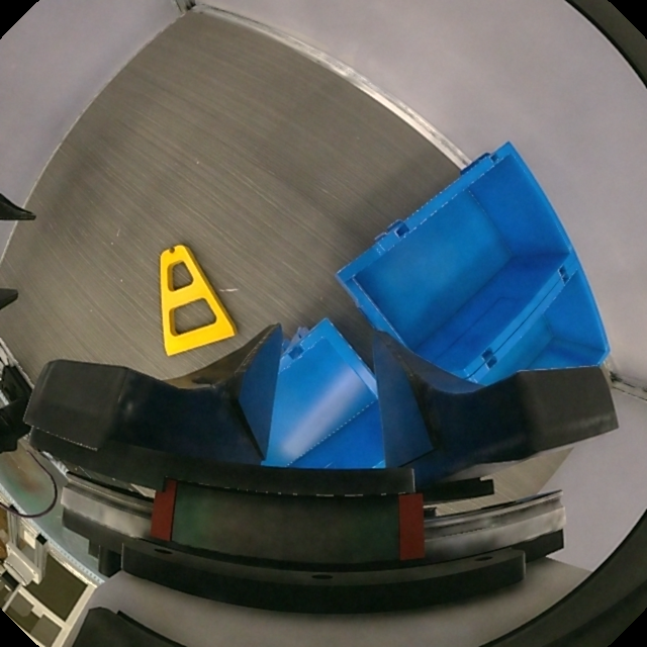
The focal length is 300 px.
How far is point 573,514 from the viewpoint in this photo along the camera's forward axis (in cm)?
34.6

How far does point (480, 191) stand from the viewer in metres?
0.321

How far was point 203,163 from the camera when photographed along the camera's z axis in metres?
0.322

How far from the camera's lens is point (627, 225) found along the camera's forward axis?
0.207m

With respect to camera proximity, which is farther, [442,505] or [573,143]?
[442,505]

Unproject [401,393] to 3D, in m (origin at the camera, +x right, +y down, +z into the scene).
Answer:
(0.027, 0.024, 0.096)

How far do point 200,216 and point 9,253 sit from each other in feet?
1.377

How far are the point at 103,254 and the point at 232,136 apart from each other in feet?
0.780

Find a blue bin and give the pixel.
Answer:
(493, 211)

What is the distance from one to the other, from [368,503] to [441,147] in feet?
1.522

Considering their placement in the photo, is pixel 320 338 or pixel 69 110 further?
pixel 69 110

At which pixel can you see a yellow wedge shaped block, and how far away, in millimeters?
[173,298], 326 millimeters

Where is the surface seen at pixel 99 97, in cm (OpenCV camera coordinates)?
(-37.3, -37.7, 28.9)

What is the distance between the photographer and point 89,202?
31.5 cm

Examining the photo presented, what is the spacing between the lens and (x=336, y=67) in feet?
1.094

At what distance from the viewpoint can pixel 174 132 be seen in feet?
1.024

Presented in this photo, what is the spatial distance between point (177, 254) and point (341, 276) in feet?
0.653

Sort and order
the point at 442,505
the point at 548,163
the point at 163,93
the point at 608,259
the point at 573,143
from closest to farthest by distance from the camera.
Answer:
the point at 573,143, the point at 548,163, the point at 608,259, the point at 163,93, the point at 442,505

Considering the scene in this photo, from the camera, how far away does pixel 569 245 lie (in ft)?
0.802
